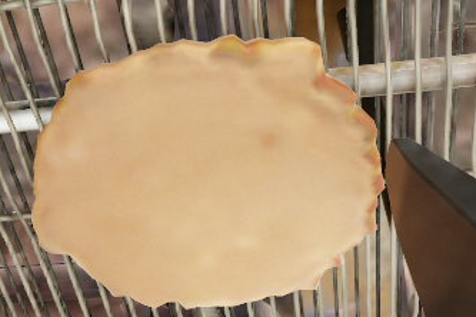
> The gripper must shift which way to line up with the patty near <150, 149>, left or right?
Left
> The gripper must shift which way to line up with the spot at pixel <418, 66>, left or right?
Right
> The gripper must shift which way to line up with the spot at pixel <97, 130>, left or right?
Left
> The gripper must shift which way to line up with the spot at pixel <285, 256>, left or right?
Right
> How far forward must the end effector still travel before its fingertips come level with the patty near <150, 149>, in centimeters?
2.0 cm
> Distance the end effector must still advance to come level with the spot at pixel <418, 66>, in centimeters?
2.9 cm
